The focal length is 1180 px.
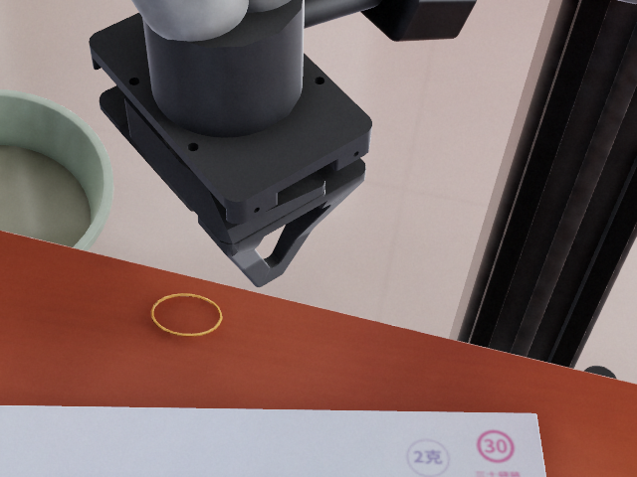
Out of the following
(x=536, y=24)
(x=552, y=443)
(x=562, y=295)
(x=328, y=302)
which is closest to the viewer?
(x=552, y=443)

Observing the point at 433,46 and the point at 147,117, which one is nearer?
the point at 147,117

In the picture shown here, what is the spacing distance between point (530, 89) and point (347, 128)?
1.299ft

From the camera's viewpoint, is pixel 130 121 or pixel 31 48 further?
pixel 31 48

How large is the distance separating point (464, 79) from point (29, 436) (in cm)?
141.4

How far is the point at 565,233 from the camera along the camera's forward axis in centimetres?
83.8

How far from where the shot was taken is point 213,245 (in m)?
1.600

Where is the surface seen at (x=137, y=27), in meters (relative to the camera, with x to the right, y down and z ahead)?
(-0.070, -0.083, 0.459)

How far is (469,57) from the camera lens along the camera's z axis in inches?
73.31

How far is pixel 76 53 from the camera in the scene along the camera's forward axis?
1.804 m

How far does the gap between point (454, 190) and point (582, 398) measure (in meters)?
1.127

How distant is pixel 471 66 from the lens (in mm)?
1850

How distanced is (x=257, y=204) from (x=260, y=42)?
58mm

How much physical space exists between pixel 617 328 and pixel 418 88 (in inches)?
19.37

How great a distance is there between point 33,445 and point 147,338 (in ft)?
0.315

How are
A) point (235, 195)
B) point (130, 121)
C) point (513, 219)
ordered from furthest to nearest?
point (513, 219)
point (130, 121)
point (235, 195)

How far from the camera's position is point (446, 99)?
180.1cm

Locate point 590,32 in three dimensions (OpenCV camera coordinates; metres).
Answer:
(0.161, -0.122, 0.694)

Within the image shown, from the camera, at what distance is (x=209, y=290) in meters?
0.599

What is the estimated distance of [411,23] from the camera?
45.6 cm

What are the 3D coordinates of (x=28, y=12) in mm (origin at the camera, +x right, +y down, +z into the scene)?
(-456, -356, 1850)

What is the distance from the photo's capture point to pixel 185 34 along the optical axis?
38.8cm

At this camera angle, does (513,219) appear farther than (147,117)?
Yes
